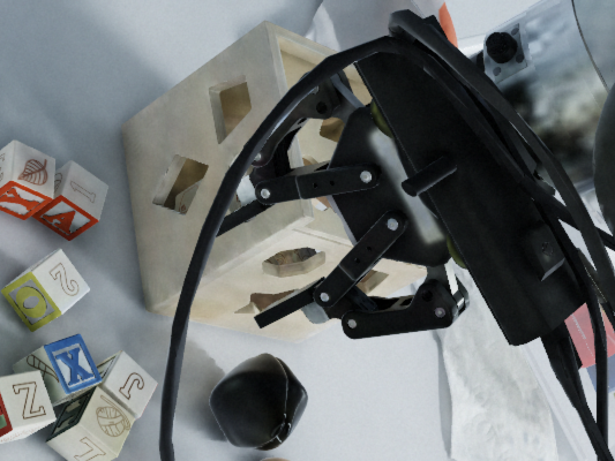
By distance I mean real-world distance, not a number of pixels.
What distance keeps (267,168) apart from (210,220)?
0.675 feet

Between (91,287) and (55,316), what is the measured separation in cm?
6.8

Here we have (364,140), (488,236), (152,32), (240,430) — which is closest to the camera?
(488,236)

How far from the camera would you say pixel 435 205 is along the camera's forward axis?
1.745ft

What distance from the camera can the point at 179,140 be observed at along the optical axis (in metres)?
0.86

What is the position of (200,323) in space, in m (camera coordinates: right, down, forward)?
(-0.070, 0.061, 0.881)

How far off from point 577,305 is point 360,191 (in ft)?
0.46

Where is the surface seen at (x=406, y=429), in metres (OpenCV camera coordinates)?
(0.074, 0.148, 0.996)

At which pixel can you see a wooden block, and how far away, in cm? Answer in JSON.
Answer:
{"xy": [23, 173], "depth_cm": 78.0}

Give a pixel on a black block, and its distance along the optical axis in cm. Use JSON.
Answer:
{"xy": [271, 412], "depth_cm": 82.4}

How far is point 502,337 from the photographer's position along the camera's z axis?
1.14m

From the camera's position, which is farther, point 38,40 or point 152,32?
point 152,32

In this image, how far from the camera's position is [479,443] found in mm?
1052

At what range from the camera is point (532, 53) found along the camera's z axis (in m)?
0.56

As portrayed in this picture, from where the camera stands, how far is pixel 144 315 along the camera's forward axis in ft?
2.78

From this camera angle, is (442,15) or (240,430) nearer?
(240,430)

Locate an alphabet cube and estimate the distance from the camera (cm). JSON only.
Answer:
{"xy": [83, 422], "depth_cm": 73.1}

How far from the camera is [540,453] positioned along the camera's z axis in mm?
1098

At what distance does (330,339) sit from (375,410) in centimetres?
6.2

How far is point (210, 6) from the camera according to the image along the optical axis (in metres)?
1.05
